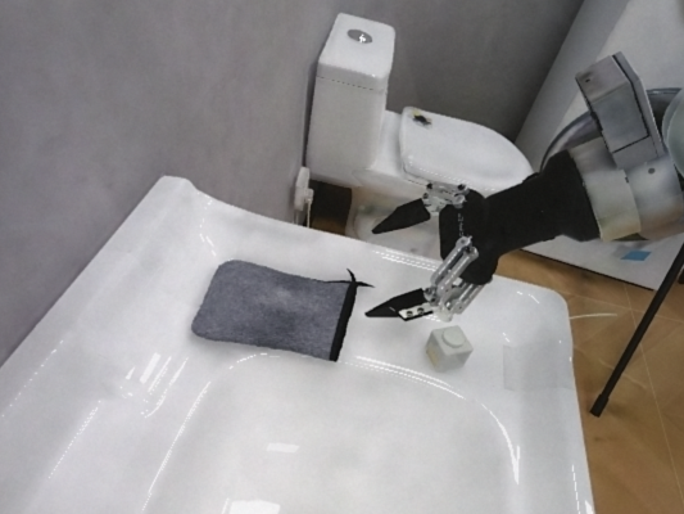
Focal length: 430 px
### How far does the camera sit from the pale gray block at pixel [448, 341] (cm)?
From the lens, the pale gray block at pixel [448, 341] is about 41.5 centimetres away.

### By what amount is the gray cloth at pixel [234, 287] deeper than the surface at [544, 211] (cm)?
Subtracting the depth of the surface at [544, 211] from that of the gray cloth at pixel [234, 287] gives 13.6 centimetres.

### How far from the camera would you say the surface at [499, 125] is (cm)?
The surface at [499, 125] lies at roughly 200.6 centimetres from the camera.

